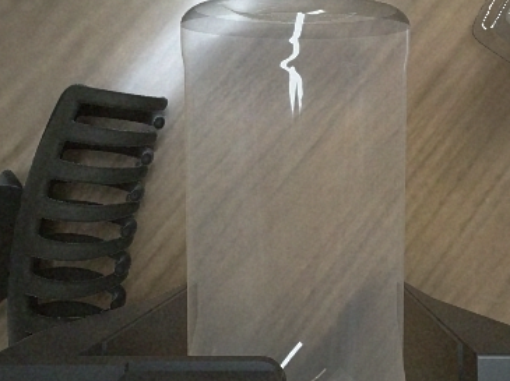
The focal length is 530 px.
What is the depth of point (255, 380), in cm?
9.3
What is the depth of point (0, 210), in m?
0.159
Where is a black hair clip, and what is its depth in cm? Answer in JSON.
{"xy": [7, 214], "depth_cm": 16.2}
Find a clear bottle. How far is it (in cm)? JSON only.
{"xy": [316, 138], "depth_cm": 13.4}
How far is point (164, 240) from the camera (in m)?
0.198
